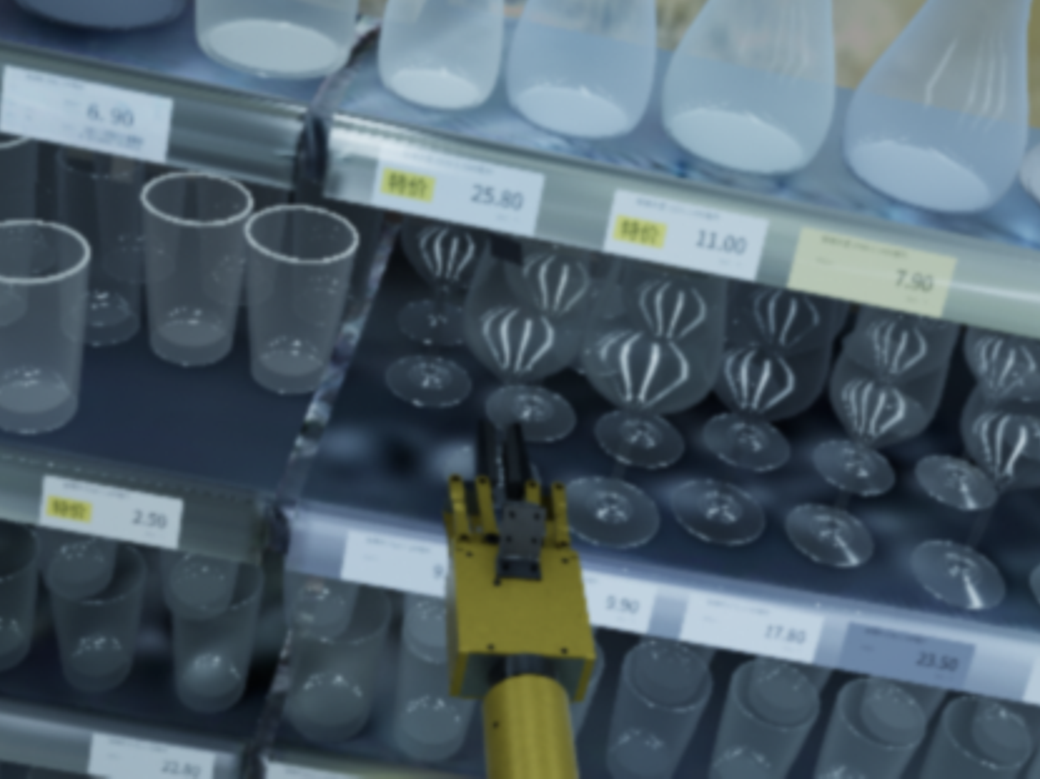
<question>Can you estimate how wide the clear glass seen at 299,244 actually is, in centimeters?</question>
<answer>7.0 centimeters</answer>
<question>At what distance from the camera does the tumbler seen at 785,697 appear, in centimeters?</question>
<answer>111.5 centimeters</answer>
